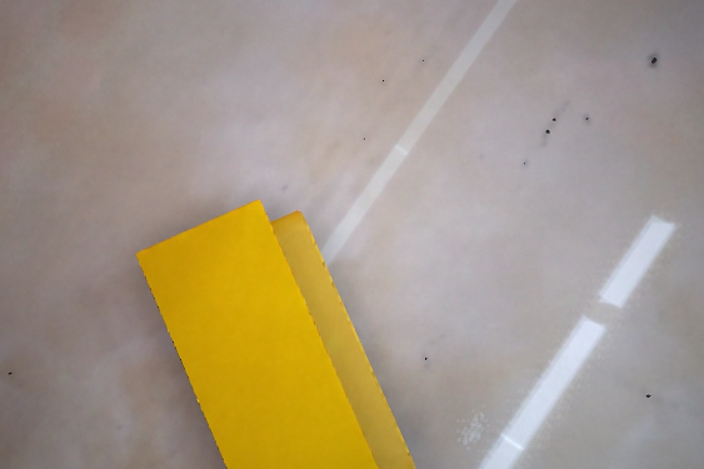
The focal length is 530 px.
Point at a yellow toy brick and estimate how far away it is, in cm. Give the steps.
Location: (259, 367)
Edges: (202, 412), (361, 342)
Apparent size = √((361 − 202)² + (412 − 342)²) = 174 px
Physical size ≈ 2.4 cm
Depth = focal length × physical size / apparent size = 530 × 2.4 / 174 = 7.3 cm
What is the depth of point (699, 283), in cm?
10.6
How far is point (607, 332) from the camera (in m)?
0.106
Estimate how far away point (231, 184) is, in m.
0.108
